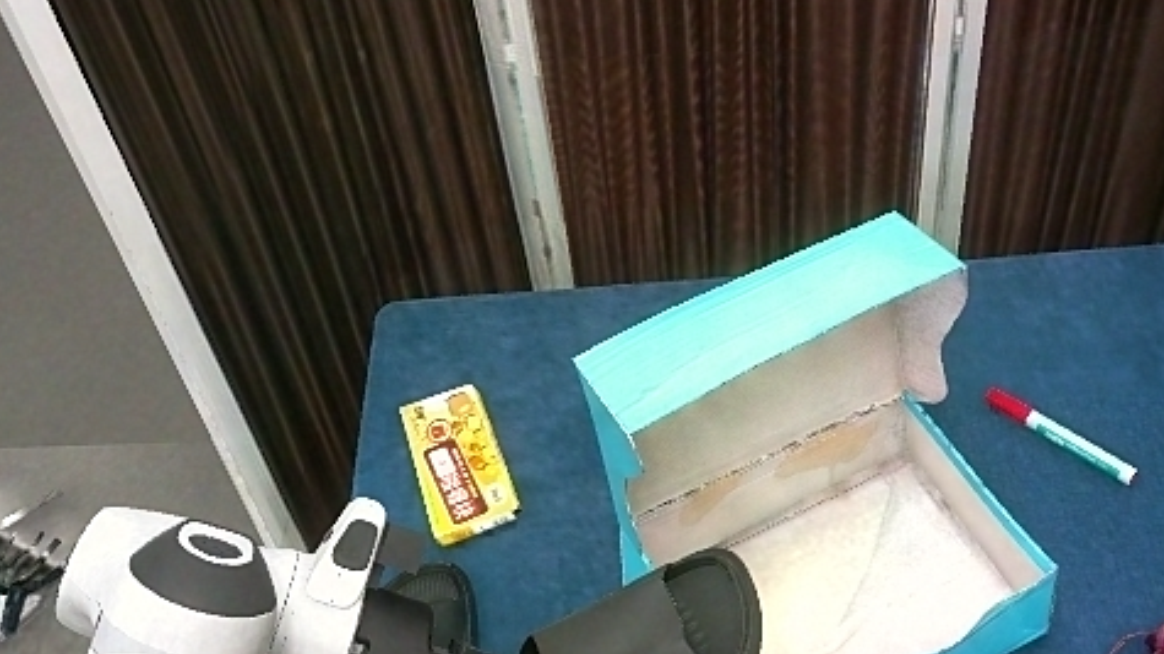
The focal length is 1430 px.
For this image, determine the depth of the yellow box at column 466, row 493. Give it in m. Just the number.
1.3

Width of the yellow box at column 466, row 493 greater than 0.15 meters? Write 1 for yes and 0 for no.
0

